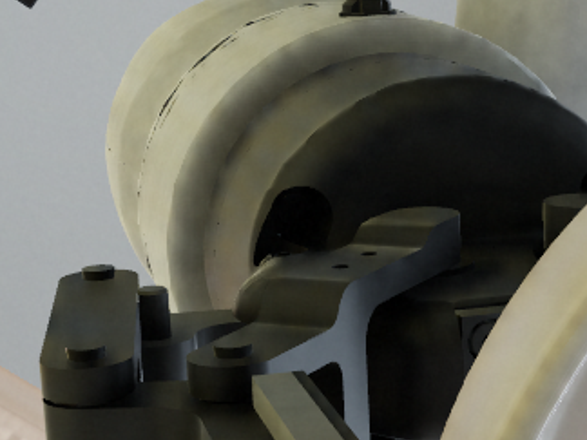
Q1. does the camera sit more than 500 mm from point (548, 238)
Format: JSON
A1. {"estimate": false}

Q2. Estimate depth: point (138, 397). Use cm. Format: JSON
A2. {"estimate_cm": 23.6}

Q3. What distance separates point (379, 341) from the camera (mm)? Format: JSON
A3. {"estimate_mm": 262}

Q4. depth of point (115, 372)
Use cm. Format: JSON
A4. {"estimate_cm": 23.4}

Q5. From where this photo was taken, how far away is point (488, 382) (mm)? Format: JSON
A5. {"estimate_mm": 136}

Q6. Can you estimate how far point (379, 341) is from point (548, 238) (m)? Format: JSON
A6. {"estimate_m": 0.040}

